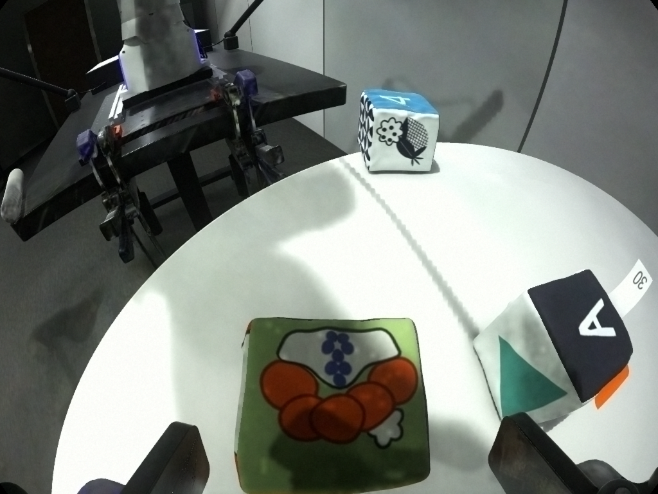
Operator: what depth is the spot at (205,309) at
Robot: approximately 20.7 cm
Operator: Please tell me the depth of the square plush toy at (338,423) as seen from the camera.
Robot: approximately 9.1 cm
Operator: So how much further back is the spot at (206,431) than the spot at (586,393), then?
Robot: approximately 6.3 cm
Operator: At what distance from the camera does the spot at (476,141) appear?
Robot: approximately 90.8 cm
Operator: Find the depth of the spot at (489,484).
Robot: approximately 11.7 cm
